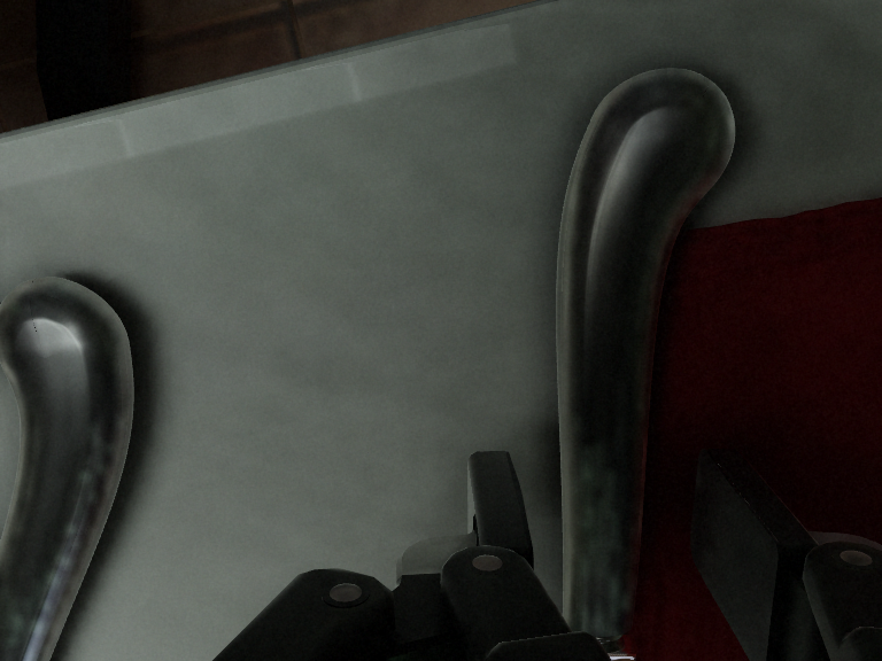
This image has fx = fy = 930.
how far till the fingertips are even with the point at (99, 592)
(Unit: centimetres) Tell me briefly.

2.2 cm from the fingertips.

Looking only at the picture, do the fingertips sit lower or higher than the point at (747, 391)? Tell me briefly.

In the picture, the fingertips appear lower than the point at (747, 391).

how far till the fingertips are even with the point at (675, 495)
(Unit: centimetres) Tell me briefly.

1.8 cm from the fingertips.

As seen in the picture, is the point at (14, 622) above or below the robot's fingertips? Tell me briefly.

The point at (14, 622) appears below the robot's fingertips in the picture.

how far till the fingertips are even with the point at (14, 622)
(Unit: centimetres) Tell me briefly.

0.8 cm from the fingertips.

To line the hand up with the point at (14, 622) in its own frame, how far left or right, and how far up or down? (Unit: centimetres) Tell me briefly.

Shift 11.1 cm to the left and 2.9 cm down.

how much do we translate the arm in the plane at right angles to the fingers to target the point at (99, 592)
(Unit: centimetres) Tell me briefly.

Roughly 9.9 cm to the left and 3.1 cm down.

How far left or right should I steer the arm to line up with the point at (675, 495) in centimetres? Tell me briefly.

2.0 cm to the right or so.

